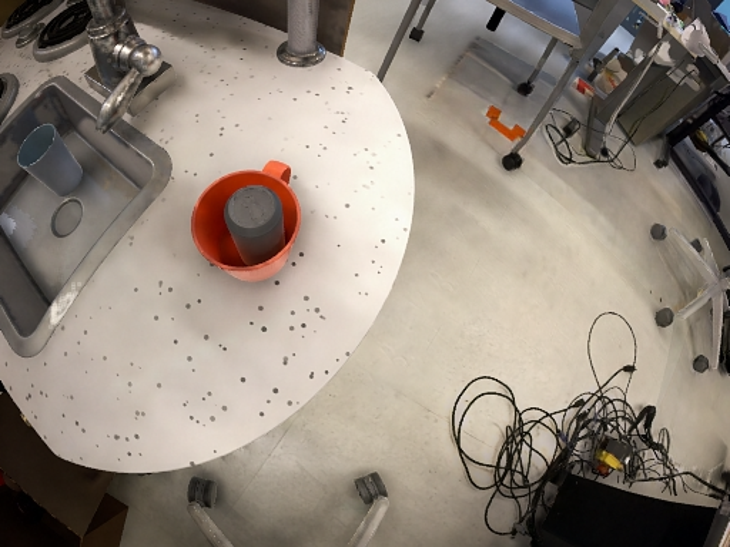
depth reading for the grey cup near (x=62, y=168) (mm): 223
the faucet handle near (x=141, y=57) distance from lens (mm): 176
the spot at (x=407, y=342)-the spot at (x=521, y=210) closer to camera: spot at (x=407, y=342)
